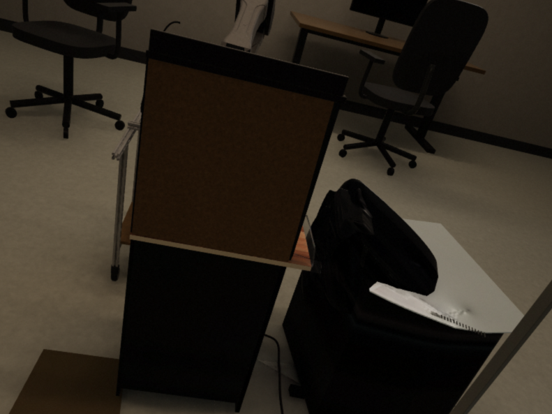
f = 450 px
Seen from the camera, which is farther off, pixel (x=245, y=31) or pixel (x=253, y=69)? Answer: pixel (x=245, y=31)
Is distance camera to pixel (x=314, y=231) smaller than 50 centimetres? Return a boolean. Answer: false
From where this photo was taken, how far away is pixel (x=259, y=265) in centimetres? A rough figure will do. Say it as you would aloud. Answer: ninety-eight centimetres
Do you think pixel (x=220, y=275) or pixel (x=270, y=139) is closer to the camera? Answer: pixel (x=270, y=139)
